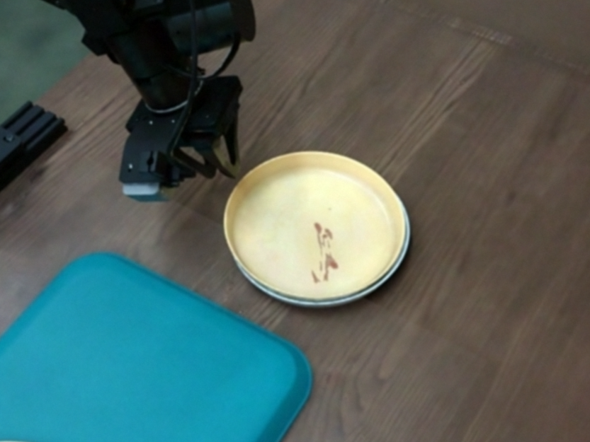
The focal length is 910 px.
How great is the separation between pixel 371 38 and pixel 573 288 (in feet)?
1.385

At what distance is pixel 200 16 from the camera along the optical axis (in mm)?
748

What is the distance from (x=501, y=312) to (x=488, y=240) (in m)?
0.087

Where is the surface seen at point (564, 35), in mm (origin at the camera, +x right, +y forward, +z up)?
(318, 1085, 218)

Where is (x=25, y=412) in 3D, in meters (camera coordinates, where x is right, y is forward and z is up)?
(-0.249, 0.836, -0.177)

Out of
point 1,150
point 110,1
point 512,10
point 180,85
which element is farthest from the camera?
point 512,10

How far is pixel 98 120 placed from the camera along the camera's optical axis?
1.090 meters

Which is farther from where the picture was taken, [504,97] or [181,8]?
[504,97]

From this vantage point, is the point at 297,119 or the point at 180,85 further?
the point at 297,119

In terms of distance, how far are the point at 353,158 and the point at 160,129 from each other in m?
0.279

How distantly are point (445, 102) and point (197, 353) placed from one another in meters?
0.431

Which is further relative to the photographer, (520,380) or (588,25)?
(588,25)

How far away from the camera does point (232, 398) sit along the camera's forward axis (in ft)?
2.729

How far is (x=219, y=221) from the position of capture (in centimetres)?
98.4

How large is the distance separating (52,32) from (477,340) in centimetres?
176.2

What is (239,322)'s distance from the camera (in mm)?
883

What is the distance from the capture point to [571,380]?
844mm

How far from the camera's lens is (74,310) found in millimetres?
901

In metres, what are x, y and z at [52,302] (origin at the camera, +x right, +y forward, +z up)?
(-0.243, 0.909, -0.082)

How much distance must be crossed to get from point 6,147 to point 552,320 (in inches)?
24.07

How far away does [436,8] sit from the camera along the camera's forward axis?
46.10 inches

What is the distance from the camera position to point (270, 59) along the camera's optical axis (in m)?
1.135

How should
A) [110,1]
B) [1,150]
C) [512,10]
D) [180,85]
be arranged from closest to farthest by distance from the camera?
[110,1]
[180,85]
[1,150]
[512,10]
